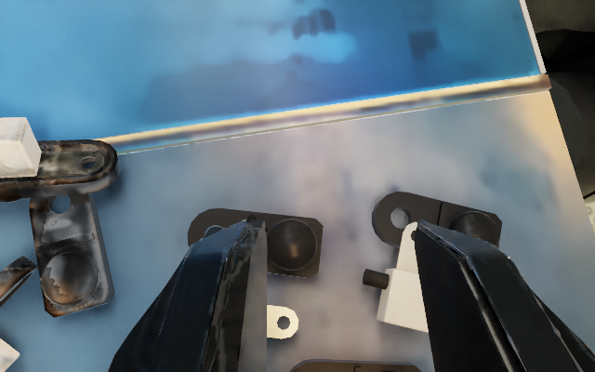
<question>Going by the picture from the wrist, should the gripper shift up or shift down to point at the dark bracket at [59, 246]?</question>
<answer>Down.</answer>
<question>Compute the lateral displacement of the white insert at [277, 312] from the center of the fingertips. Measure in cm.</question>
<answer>I'd say 1.6cm to the left.</answer>
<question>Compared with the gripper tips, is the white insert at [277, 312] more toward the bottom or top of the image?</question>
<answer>The white insert at [277, 312] is closer to the bottom edge than the gripper tips.</answer>
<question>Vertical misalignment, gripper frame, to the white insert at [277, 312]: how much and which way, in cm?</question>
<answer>4.6cm down relative to the gripper axis.</answer>
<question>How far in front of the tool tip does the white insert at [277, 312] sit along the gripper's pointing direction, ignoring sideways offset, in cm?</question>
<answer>Roughly 2.2cm.</answer>
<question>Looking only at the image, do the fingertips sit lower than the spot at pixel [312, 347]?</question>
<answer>No.</answer>
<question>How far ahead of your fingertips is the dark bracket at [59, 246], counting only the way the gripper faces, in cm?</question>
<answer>2.9cm forward.</answer>
